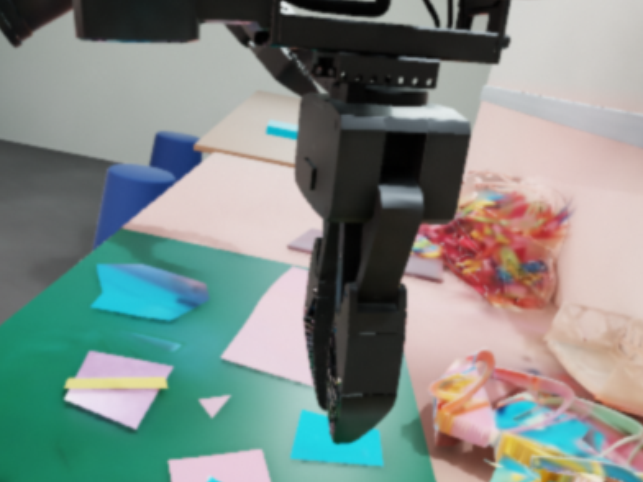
Question: Where along the depth axis is the pink sheet at x=136, y=402, counting from the camera? Report lengths in mm.
Answer: 451 mm.

Question: depth check: the spot at x=424, y=171 beyond the beige plastic basket at x=630, y=382?
Answer: No.

Question: How far off is the beige plastic basket at x=630, y=382 from the pink sheet at x=136, y=402? Report lengths in mm.
Answer: 484 mm.

Question: Let me know whether the spot at x=64, y=336 is farther from the camera than 260 mm.
Answer: Yes.

Question: Of the spot at x=22, y=361 and the spot at x=330, y=209, which one is farther from the camera?
Answer: The spot at x=22, y=361.

